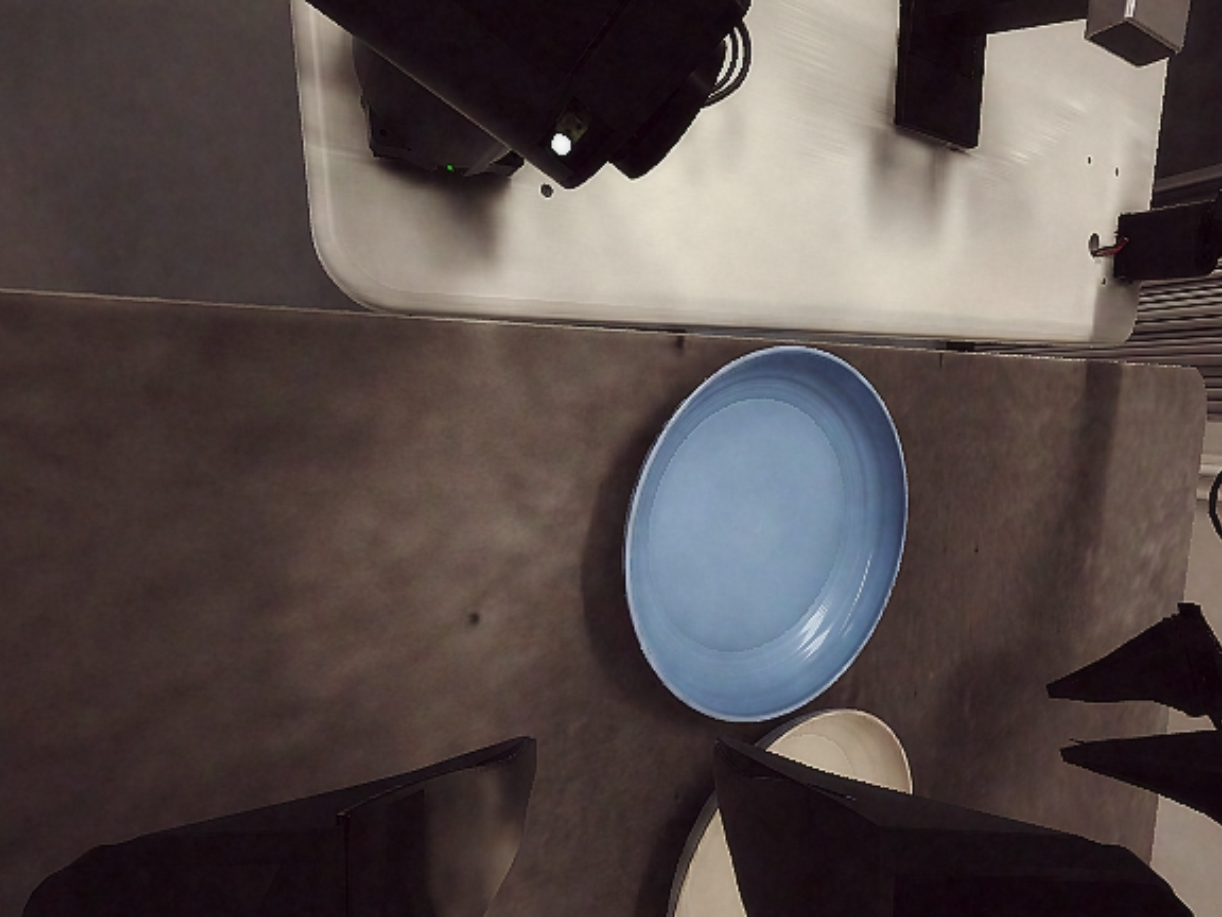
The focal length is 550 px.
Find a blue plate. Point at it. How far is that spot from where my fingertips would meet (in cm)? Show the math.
Where the fingertips would meet: at (620, 747), depth ≈ 13.0 cm
Blue plate: at (713, 548), depth ≈ 29.7 cm
Ahead = object depth - fingertip depth = 29.7 - 13.0 = 16.7 cm
Right of the fingertips ≈ 4.8 cm
Down from the fingertips ≈ -1.9 cm
Total distance = √(ahead² + right² + down²) = √(16.7² + 4.8² + (-1.9)²) = 17.5 cm
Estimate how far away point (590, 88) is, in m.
0.102
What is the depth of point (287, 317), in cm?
19.5
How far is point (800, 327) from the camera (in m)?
0.314
